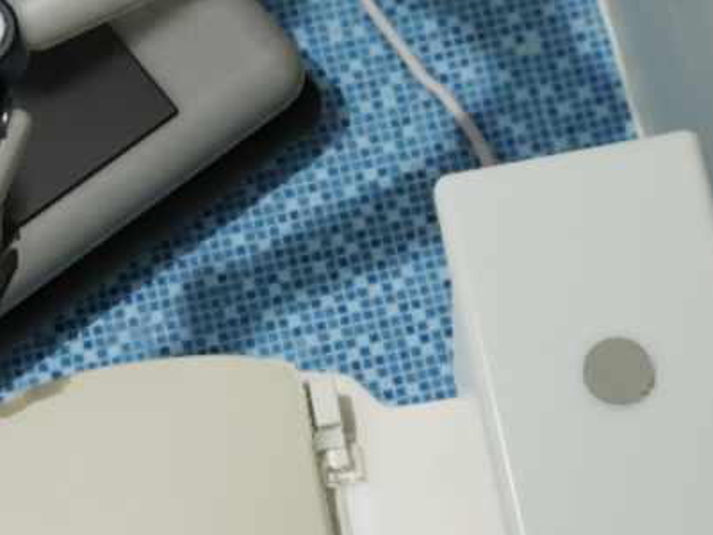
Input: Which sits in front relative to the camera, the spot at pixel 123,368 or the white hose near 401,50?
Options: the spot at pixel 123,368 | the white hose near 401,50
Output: the spot at pixel 123,368
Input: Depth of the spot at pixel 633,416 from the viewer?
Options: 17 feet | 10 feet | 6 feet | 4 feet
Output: 6 feet
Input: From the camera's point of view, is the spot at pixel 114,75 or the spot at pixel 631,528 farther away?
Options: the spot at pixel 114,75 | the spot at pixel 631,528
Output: the spot at pixel 114,75
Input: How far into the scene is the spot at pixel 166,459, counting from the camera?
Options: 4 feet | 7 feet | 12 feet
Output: 7 feet
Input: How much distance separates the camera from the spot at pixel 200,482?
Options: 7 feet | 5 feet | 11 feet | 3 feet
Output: 7 feet
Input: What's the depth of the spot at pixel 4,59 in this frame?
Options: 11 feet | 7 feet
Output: 7 feet
